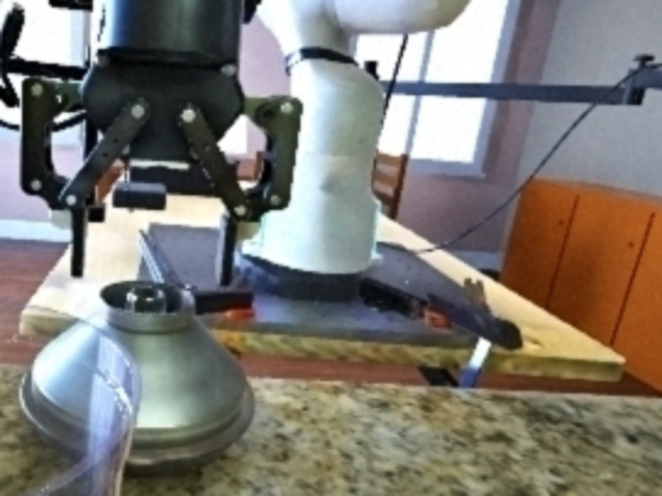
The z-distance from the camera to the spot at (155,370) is 0.269 m.
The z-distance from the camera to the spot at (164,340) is 0.279 m.
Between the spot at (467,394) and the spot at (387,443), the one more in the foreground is the spot at (387,443).
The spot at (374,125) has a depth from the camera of 0.692 m.
